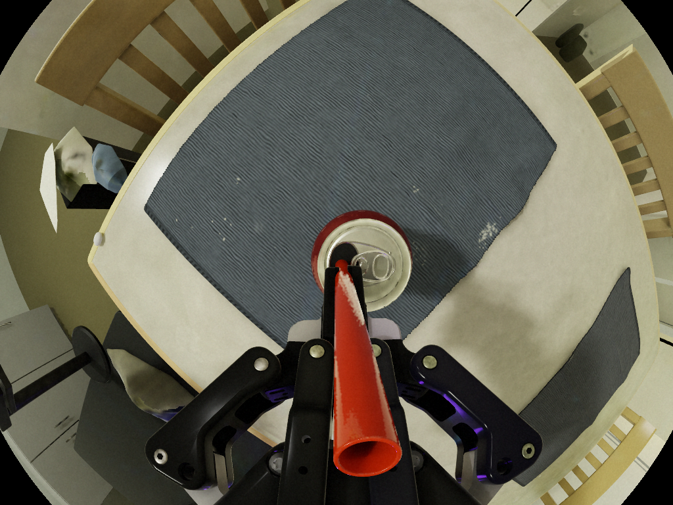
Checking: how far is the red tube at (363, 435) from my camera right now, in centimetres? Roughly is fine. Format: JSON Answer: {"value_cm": 2}
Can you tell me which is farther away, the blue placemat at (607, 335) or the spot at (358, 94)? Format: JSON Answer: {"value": "blue placemat at (607, 335)"}
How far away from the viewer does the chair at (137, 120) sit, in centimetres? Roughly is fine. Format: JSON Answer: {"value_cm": 28}
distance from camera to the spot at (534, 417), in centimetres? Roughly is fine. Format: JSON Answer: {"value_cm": 30}
